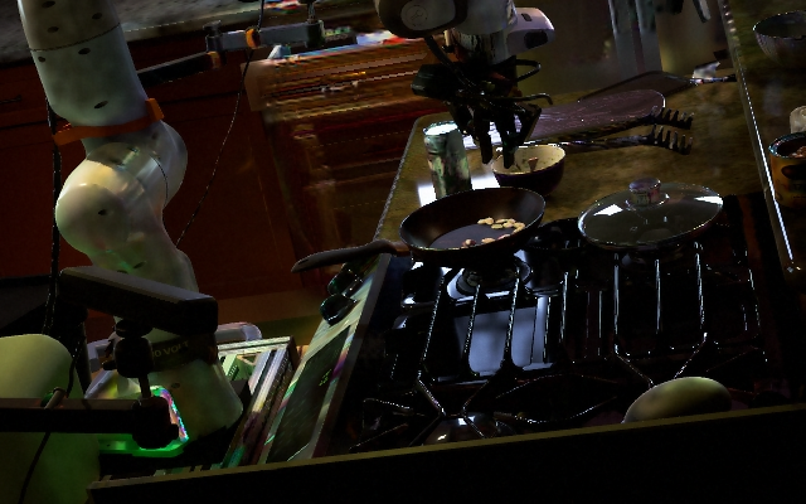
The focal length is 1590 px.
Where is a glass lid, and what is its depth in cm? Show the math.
Pixel: (647, 217)
Edge pixels: (578, 219), (722, 208)
Apparent size = sqrt((722 - 578)^2 + (219 - 208)^2) = 144 px
Physical size: about 19.1 cm
Distance = focal length * physical size / apparent size = 1590 * 19.1 / 144 = 210.9 cm
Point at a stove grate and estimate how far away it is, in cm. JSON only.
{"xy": [568, 294], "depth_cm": 201.6}
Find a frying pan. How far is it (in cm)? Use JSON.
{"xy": [421, 228], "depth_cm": 219.2}
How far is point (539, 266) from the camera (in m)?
2.180
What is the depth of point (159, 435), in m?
1.375
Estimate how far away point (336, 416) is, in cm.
190.5
